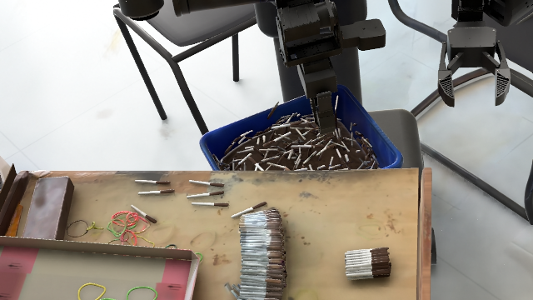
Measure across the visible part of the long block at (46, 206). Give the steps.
True size ~ 6.9 cm
Endpoints: (31, 203), (69, 211)
Size in the image = sqrt((69 - 31)**2 + (211 - 203)**2) = 39 px
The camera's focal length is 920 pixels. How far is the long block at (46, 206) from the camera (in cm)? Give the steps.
Distance = focal length * true size / size in the image = 920 * 6.9 / 39 = 162.8 cm
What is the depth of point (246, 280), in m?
1.446
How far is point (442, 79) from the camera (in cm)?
153.1
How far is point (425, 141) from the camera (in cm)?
284.3
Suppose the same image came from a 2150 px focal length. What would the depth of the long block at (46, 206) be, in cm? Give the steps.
Distance = focal length * true size / size in the image = 2150 * 6.9 / 39 = 380.4 cm
